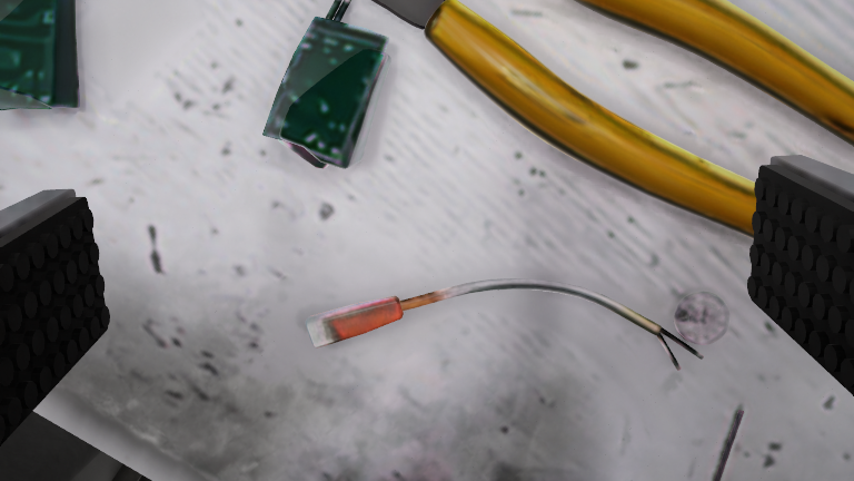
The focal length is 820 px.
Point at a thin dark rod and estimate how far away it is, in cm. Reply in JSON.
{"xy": [720, 471], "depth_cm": 21.8}
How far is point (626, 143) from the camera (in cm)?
19.5
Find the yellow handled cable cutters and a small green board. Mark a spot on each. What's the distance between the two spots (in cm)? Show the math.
Yellow handled cable cutters: pixel (594, 123), depth ≈ 19.4 cm
Small green board: pixel (304, 116), depth ≈ 18.9 cm
Gap across the image ≈ 6.8 cm
Depth gap = 19.4 - 18.9 = 0.5 cm
Distance = sqrt(gap across the image^2 + depth gap^2) = sqrt(6.8^2 + 0.5^2) = 6.8 cm
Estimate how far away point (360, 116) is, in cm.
18.7
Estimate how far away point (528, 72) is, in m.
0.193
